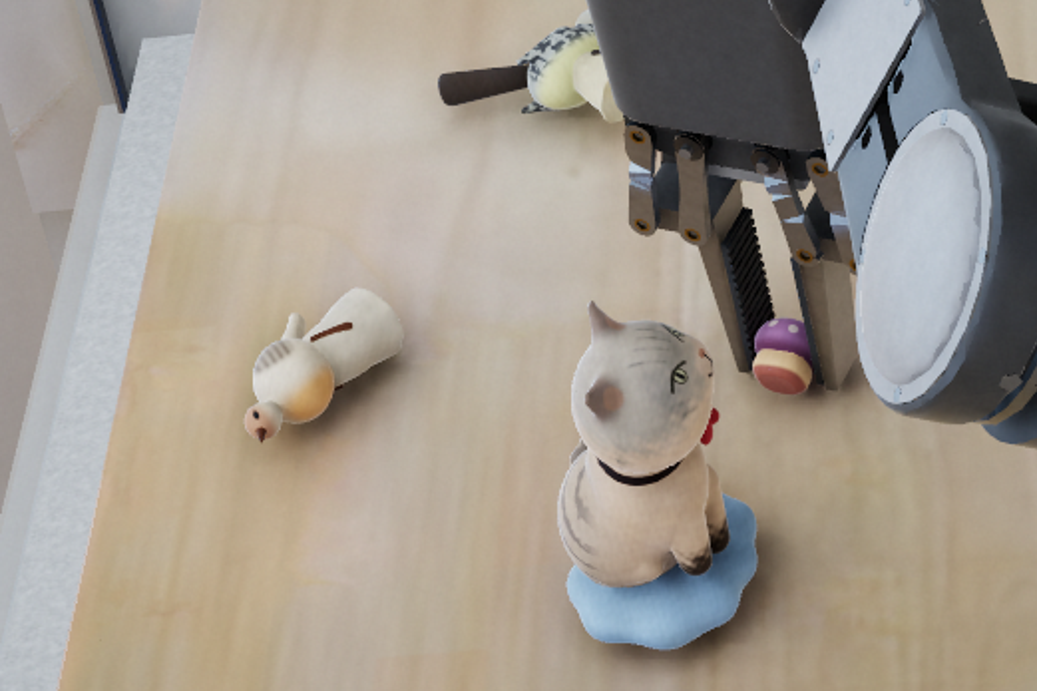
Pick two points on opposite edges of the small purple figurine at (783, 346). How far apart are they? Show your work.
True span ≈ 2.7 cm
Opposite edges: (783, 319), (783, 394)
Apparent span = 394 − 319 = 75 px
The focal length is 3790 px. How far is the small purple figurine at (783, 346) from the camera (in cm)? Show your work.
Distance = focal length × true span / apparent span = 3790 × 2.7 / 75 = 136.4 cm
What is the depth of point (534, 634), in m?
1.256
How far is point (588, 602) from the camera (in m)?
1.241
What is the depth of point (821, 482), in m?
1.297
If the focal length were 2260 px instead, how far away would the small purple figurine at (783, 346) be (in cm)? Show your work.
Distance = focal length × true span / apparent span = 2260 × 2.7 / 75 = 81.4 cm
